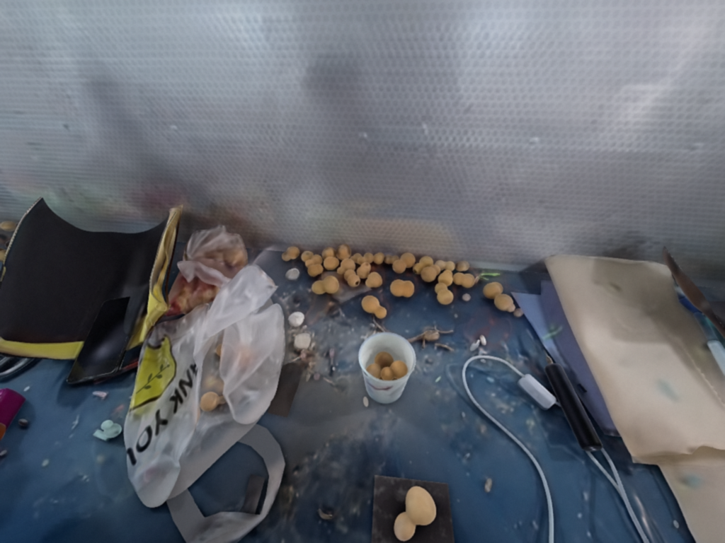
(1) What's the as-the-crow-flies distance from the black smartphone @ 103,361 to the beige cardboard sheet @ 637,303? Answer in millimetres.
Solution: ~870 mm
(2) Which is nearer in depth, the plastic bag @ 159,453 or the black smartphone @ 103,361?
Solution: the plastic bag
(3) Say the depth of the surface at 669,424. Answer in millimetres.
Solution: ~320 mm
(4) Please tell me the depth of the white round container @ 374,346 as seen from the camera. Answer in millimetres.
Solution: ~383 mm
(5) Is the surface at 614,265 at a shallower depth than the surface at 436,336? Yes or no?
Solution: no
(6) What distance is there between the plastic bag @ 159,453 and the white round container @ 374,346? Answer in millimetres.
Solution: ~277 mm
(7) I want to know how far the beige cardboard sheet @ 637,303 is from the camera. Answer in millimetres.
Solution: ~482 mm
